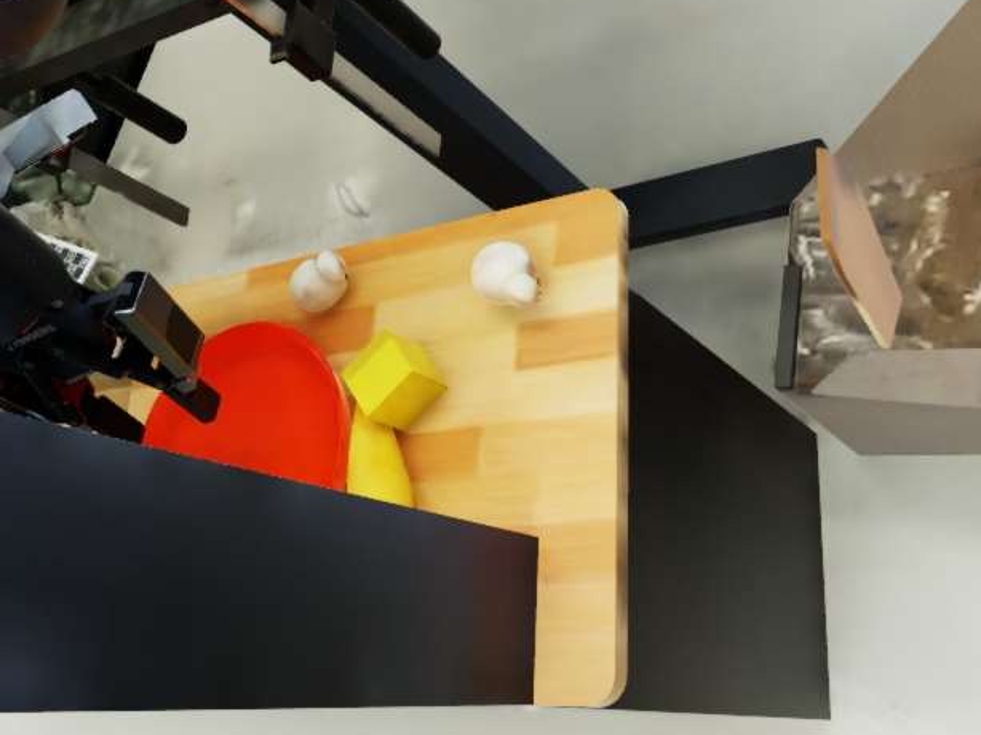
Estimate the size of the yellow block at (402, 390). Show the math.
Real size ≈ 5.1 cm
Edge pixels: (362, 350), (424, 412)
Size in the image = √((424 - 362)² + (412 - 350)²) = 88 px
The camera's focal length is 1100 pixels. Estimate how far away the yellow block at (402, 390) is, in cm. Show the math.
Depth = focal length × real size / size in the image = 1100 × 5.1 / 88 = 63.8 cm
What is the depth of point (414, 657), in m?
0.488
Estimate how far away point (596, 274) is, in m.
0.625
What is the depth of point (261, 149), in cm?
166.5
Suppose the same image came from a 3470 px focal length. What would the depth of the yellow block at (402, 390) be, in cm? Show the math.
Depth = focal length × real size / size in the image = 3470 × 5.1 / 88 = 201.1 cm
